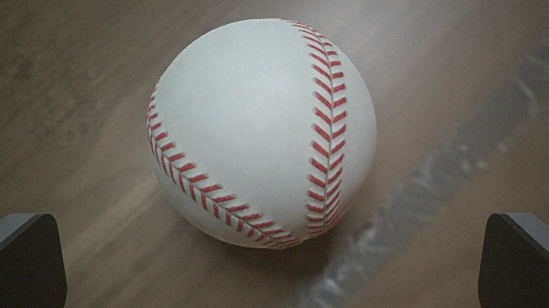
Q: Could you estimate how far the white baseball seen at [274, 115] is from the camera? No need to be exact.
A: 12 centimetres
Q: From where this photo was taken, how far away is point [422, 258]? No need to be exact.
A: 18 centimetres
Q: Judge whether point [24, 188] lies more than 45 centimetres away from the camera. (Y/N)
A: N
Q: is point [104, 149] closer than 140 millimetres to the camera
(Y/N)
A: N
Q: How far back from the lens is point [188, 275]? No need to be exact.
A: 18 centimetres
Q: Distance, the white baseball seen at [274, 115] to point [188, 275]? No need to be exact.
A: 9 centimetres
